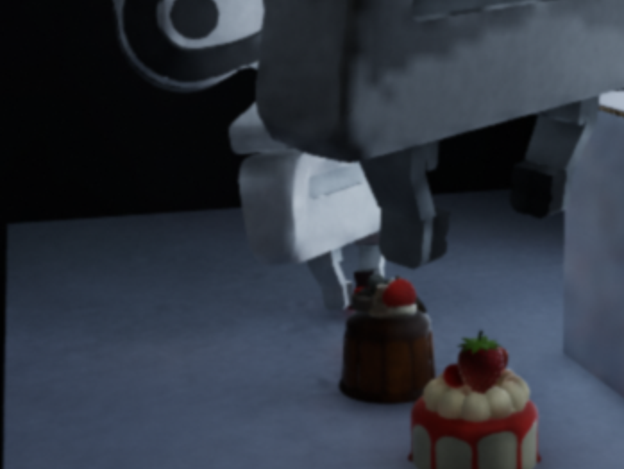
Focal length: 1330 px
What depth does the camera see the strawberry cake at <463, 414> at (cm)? The strawberry cake at <463, 414> is at a depth of 65.8 centimetres.
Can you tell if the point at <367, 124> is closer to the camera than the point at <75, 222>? Yes.
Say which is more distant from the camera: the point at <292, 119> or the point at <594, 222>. Between the point at <292, 119> and the point at <594, 222>, the greater distance from the camera belongs to the point at <594, 222>.
